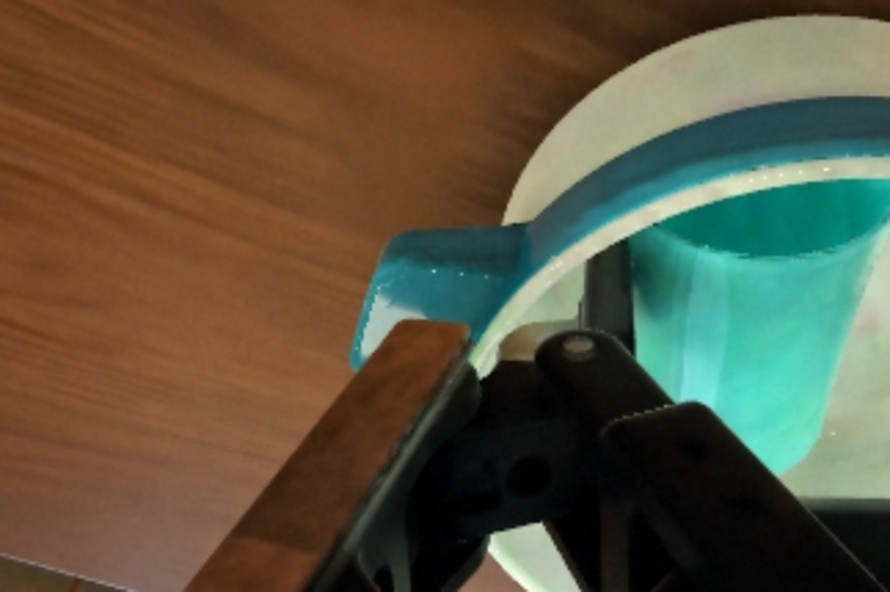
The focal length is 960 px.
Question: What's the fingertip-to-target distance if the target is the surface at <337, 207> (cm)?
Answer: 9.8

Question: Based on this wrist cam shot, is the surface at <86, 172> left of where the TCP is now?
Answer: Yes.

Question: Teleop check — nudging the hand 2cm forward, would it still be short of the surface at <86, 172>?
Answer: Yes.

